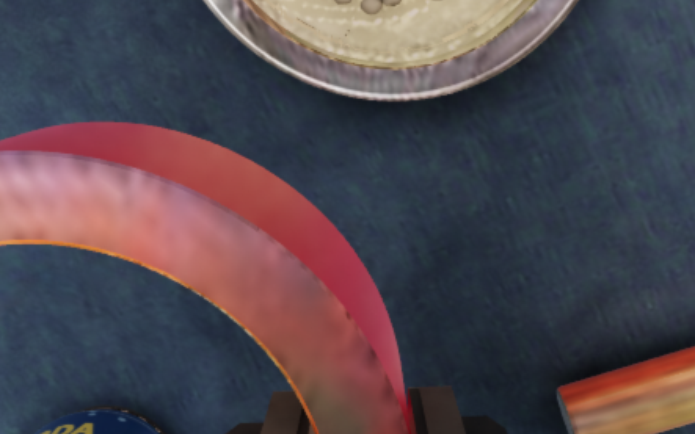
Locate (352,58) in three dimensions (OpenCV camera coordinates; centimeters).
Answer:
(0.1, -5.0, 31.1)

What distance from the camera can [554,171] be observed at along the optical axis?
350mm

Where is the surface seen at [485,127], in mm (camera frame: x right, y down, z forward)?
(49, -32, 347)

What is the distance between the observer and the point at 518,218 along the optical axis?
35.3 cm

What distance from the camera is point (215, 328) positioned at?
362 mm

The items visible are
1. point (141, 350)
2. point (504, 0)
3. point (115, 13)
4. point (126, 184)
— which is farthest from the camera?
point (141, 350)

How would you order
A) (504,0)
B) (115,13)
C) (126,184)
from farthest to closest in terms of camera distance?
(115,13) → (504,0) → (126,184)

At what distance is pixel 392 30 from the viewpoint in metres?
0.32

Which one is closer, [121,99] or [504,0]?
[504,0]

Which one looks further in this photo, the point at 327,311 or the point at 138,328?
the point at 138,328

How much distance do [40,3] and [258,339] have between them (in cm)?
24.6

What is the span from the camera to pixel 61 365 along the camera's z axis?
36.6cm

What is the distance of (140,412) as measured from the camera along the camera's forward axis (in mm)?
369

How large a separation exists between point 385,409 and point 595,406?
227mm

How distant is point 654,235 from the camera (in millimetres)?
354

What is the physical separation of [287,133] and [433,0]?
0.07 metres

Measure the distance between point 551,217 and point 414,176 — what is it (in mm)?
51

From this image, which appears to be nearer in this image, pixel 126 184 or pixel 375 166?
pixel 126 184

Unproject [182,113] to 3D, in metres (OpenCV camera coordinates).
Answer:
(-0.058, -0.037, 0.347)

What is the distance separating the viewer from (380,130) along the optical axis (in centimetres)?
34.8

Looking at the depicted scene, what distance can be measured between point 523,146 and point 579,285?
0.182 ft

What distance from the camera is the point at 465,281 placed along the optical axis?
1.174 feet

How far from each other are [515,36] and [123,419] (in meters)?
0.19
